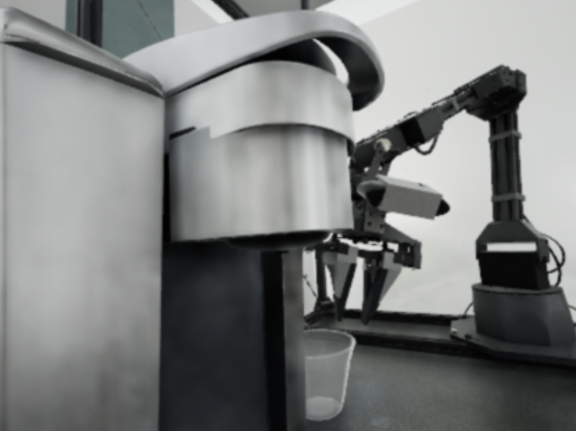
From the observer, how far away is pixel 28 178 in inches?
4.43

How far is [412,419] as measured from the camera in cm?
32.3

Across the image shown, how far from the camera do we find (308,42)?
0.155 m

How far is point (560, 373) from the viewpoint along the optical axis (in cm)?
39.3

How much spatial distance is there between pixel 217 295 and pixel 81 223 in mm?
112

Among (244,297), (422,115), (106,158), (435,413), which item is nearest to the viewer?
(106,158)

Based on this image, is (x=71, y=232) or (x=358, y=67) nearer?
(x=71, y=232)

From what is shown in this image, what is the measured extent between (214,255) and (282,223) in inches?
3.85

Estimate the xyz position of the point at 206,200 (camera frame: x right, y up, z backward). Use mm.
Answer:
(-40, 8, -149)

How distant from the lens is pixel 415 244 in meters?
0.374

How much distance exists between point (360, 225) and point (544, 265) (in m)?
0.333

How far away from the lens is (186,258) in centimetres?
19.6

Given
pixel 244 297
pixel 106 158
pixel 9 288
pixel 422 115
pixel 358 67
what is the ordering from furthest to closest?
pixel 422 115 > pixel 244 297 > pixel 358 67 > pixel 106 158 > pixel 9 288

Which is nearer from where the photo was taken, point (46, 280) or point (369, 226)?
point (46, 280)

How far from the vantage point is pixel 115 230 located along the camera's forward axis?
0.440ft

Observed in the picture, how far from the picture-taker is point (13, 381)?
0.108m

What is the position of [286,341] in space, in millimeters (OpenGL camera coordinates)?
(0, -102, -247)

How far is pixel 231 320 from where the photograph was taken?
0.226 meters

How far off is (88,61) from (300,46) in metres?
0.097

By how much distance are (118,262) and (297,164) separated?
92mm

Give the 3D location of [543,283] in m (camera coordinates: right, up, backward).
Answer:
(0.394, -0.103, -0.448)

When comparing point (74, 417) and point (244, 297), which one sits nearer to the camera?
point (74, 417)

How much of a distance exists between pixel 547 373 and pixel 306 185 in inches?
18.90
